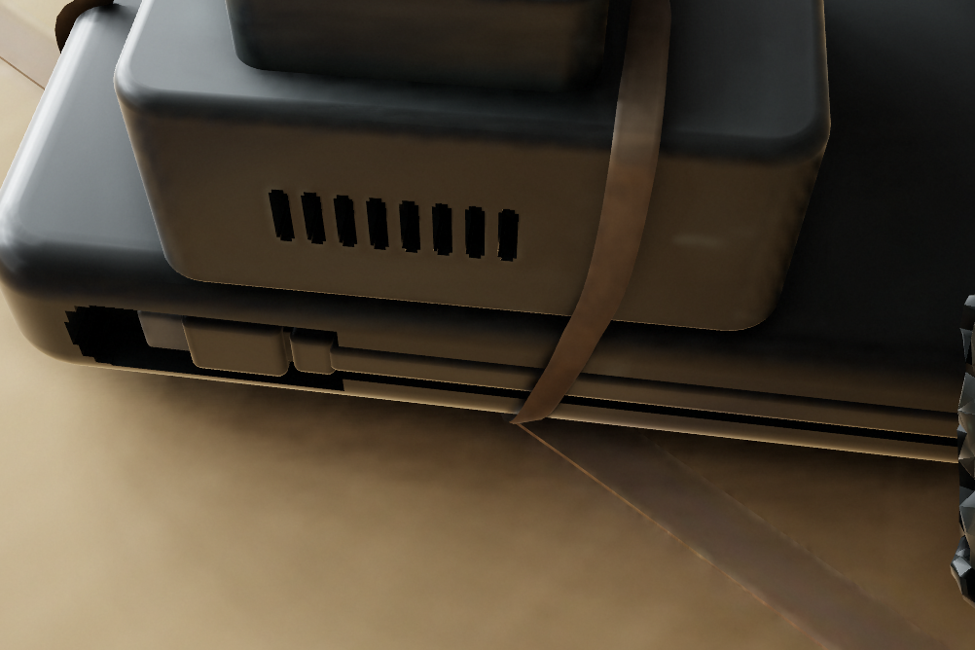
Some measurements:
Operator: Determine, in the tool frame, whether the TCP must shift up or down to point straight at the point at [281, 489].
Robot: Go down.
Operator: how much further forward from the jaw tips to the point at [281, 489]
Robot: It's 3.0 inches.
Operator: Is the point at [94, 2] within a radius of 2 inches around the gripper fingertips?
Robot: No
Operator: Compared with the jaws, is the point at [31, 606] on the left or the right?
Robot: Going by the photo, left.
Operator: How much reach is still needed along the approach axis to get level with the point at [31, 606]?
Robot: That'd be 2.4 inches.
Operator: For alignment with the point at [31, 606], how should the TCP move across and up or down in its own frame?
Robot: The gripper should go 1.6 inches left and 2.3 inches down.
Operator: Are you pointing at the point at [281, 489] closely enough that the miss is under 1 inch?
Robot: No
